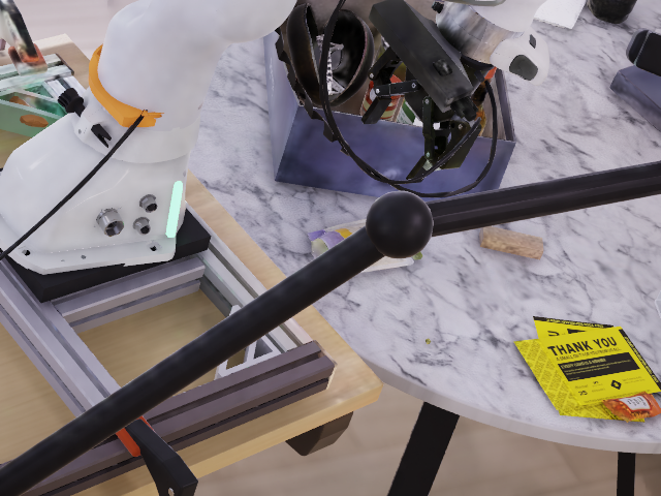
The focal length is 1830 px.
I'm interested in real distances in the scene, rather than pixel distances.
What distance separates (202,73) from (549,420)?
0.560 metres

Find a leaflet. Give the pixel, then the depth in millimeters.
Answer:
(548, 324), 2102 millimeters

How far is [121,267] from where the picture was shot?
6.004ft

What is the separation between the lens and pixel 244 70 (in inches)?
91.04

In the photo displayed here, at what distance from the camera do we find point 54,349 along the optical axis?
1.750 metres

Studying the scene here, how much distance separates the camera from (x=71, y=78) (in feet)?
6.776

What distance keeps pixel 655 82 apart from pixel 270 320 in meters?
1.225

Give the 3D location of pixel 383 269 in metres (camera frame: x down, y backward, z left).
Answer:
(0.024, -2.084, -0.061)

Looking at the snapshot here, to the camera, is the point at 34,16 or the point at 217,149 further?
the point at 34,16

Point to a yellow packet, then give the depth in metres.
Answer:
(573,364), 2.058 metres

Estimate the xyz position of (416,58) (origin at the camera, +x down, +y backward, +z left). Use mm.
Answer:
(-192, -1850, -87)

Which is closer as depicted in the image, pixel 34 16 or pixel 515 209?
pixel 515 209

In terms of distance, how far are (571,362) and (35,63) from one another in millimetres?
690

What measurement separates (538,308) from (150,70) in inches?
24.32

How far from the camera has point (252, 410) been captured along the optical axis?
179.2cm

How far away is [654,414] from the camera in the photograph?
202.9 cm

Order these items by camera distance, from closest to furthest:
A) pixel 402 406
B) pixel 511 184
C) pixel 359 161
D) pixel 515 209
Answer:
pixel 515 209 → pixel 359 161 → pixel 511 184 → pixel 402 406

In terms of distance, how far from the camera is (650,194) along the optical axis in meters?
1.505

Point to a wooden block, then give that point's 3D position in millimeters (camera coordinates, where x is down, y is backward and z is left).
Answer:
(507, 239), at (-10, -2176, -211)

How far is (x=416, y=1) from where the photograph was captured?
2375 mm

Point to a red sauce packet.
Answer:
(632, 411)
